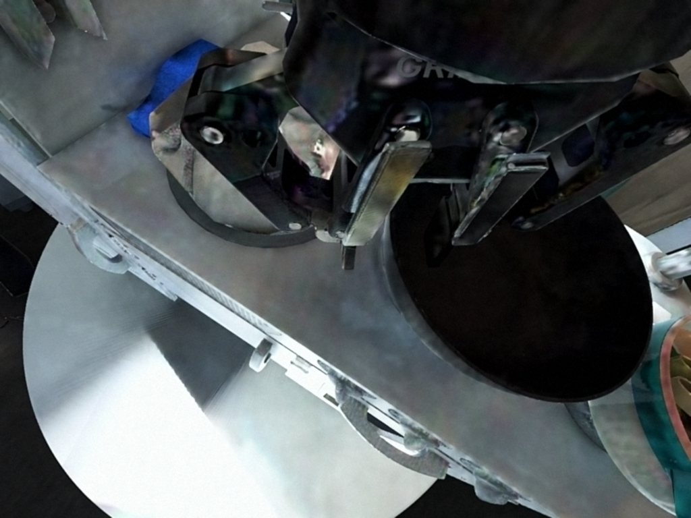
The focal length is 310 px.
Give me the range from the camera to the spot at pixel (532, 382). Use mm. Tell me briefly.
Roughly 185 mm.
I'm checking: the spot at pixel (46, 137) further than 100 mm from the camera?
Yes
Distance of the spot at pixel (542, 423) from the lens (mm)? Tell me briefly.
The depth is 239 mm.
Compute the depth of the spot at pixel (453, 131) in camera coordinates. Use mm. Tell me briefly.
The spot at pixel (453, 131) sits about 83 mm away.
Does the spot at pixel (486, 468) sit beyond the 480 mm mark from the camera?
No
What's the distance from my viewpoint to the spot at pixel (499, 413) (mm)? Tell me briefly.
I'd say 235 mm.
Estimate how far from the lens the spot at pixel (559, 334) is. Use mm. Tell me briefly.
Estimated at 218 mm.
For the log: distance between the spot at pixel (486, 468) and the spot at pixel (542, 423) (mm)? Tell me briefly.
About 60 mm, straight-line.
